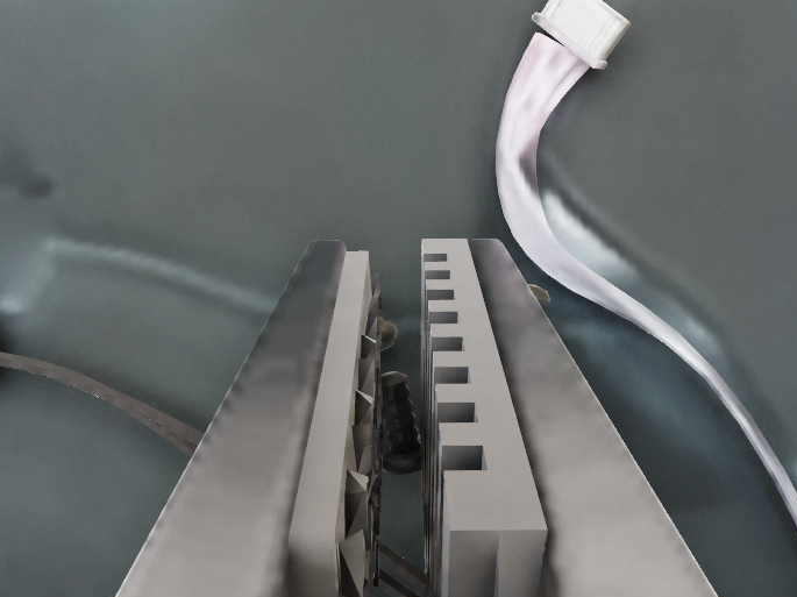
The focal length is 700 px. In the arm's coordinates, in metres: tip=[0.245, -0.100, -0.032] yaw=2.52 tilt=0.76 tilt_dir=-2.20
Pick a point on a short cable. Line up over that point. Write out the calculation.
Short cable: pixel (540, 65)
Spot straight below the gripper: (403, 416)
Gap right in the image ~ 0.022 m
Gap up in the image ~ 0.054 m
Image right, in the arm's axes = (cos(yaw), sin(yaw)) = (cos(2.52), sin(2.52)) = (-0.813, 0.582)
Image up, in the arm's axes = (-sin(yaw), cos(yaw)) = (-0.582, -0.813)
Move = gap right * image right + gap up * image up = 0.022 * (-0.813, 0.582) + 0.054 * (-0.582, -0.813) = (-0.049, -0.031) m
Target = tip + move = (0.245, -0.100) + (-0.049, -0.031) = (0.196, -0.131) m
Length of the move = sqrt((-0.049)**2 + (-0.031)**2) = 0.058 m
Lined up before the move (within 0.02 m)? 0.058 >= 0.02, so no
